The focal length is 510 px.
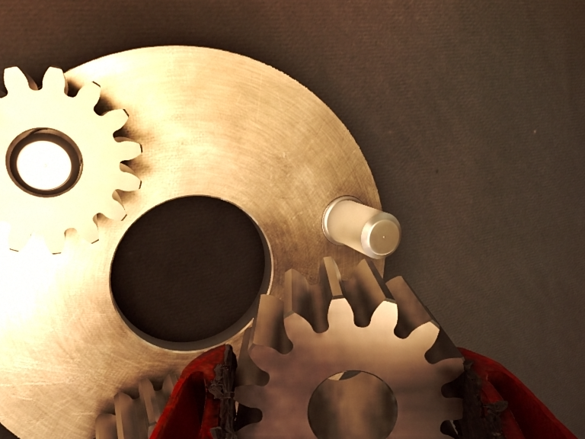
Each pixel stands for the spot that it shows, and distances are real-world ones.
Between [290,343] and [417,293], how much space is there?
0.125 meters

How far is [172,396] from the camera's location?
7.9 centimetres

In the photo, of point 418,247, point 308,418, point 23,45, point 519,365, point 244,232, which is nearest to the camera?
point 308,418

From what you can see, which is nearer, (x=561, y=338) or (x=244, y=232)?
(x=244, y=232)

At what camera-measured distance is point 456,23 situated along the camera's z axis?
0.612ft

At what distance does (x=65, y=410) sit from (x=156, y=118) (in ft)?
0.298

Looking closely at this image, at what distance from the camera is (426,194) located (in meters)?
0.196

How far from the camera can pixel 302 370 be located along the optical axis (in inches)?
3.42

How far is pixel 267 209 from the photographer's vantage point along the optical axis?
6.47 inches

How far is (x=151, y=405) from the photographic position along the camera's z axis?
0.470 ft

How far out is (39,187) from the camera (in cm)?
11.5

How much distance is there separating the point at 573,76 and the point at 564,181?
1.72 inches

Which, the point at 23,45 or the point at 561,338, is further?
the point at 561,338

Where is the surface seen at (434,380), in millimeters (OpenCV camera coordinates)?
(24, 28, 87)

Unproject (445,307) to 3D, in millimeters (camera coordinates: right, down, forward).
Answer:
(63, 36, 210)

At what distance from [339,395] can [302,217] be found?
0.238 ft

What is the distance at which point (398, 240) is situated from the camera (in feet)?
0.508
